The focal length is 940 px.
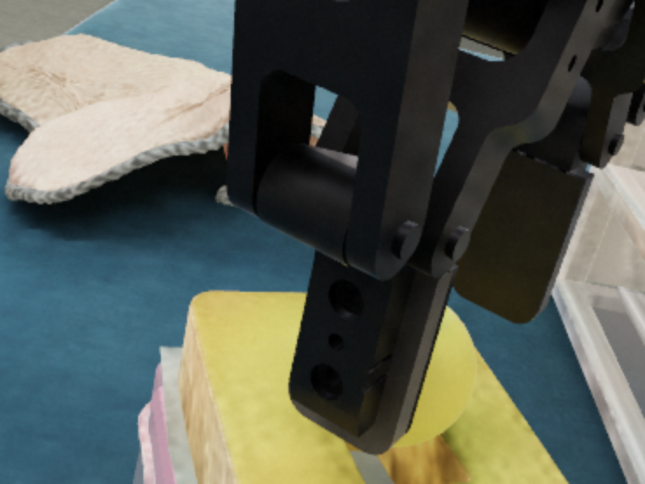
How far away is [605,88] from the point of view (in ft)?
0.583

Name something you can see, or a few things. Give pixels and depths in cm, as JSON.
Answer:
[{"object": "flat case", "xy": [161, 434], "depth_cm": 22.4}, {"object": "beige cloth", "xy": [86, 103], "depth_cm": 47.9}]

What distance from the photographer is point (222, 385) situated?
0.197 m

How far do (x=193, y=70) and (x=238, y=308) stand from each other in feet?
0.956

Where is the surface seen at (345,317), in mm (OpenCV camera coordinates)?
(4, 12, 145)

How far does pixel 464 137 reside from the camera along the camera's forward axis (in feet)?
0.428

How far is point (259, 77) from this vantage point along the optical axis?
0.374 feet

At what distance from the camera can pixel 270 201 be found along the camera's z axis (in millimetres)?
122

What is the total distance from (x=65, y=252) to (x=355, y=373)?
267 millimetres

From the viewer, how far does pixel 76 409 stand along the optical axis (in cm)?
30.3

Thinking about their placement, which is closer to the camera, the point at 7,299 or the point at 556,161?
the point at 556,161

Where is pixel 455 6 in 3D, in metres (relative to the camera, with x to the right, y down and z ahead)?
(0.015, -0.026, 0.104)

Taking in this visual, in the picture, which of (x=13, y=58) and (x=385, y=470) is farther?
(x=13, y=58)

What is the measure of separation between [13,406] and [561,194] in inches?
7.51

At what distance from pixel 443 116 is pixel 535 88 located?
0.79 inches

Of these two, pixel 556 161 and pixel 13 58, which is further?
pixel 13 58

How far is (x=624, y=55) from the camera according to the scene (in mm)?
170

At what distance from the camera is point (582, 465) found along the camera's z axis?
328 mm
